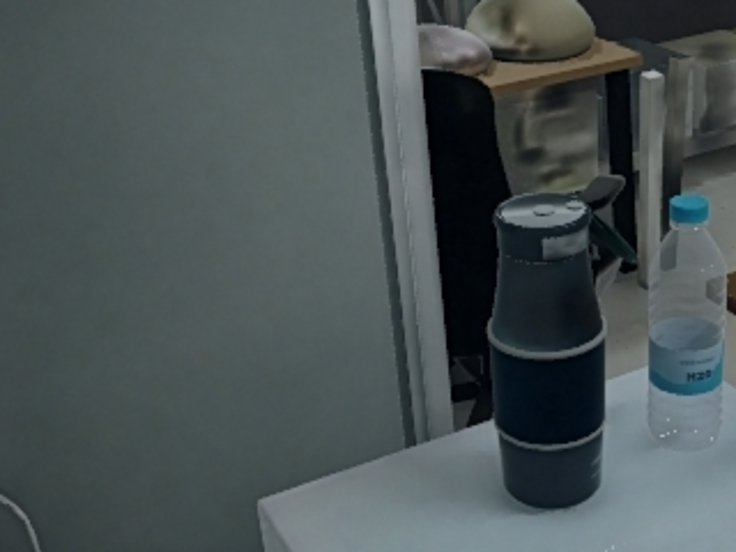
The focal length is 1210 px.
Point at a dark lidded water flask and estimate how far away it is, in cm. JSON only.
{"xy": [553, 382], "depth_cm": 93.4}
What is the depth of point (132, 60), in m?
1.12
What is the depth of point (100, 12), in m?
1.09
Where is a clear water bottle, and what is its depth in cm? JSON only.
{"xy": [675, 415], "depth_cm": 103.9}
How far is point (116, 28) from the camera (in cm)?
110.5
